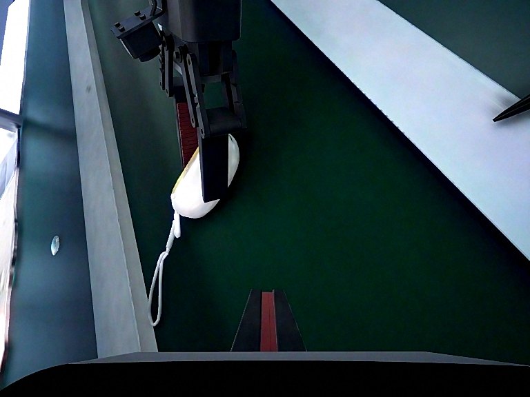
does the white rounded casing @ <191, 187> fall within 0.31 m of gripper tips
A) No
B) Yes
B) Yes
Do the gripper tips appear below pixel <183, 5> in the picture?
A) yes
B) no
A) yes
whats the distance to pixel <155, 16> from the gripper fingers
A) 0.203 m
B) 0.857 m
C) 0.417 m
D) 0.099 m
A) 0.203 m
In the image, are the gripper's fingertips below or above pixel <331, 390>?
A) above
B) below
A) above
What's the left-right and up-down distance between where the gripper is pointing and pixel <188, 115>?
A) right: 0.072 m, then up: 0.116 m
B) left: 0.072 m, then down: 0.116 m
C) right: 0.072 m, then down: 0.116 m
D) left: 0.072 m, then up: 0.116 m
D) left: 0.072 m, then up: 0.116 m
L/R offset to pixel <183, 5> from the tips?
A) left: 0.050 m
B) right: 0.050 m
A) left: 0.050 m
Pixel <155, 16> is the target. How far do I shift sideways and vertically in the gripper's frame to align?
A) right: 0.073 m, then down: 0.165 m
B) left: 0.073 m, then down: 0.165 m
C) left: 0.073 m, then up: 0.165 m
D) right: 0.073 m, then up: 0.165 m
C) left: 0.073 m, then up: 0.165 m
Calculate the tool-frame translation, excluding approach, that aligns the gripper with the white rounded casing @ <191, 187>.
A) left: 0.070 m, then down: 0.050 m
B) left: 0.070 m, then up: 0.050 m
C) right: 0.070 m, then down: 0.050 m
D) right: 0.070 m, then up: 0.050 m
B) left: 0.070 m, then up: 0.050 m
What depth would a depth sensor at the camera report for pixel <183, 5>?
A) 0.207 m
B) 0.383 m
A) 0.207 m
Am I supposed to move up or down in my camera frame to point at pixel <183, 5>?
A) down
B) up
B) up
